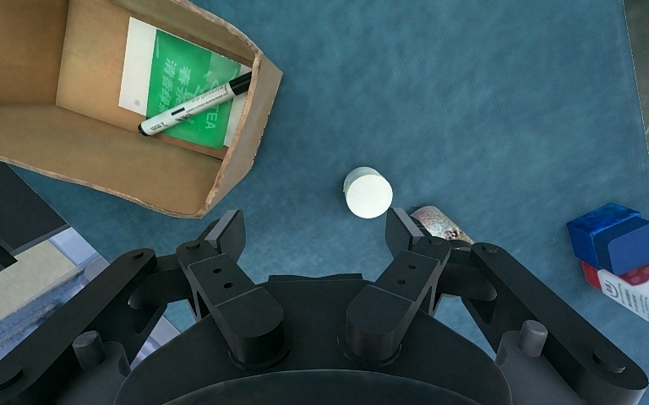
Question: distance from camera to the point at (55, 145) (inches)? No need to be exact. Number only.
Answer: 9

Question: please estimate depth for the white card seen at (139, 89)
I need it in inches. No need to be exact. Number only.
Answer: 12

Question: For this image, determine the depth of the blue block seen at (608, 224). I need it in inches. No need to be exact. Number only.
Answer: 14

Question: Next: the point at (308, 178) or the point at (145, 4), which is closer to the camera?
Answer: point at (145, 4)

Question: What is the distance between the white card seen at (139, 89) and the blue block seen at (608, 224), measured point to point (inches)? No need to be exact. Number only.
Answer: 23

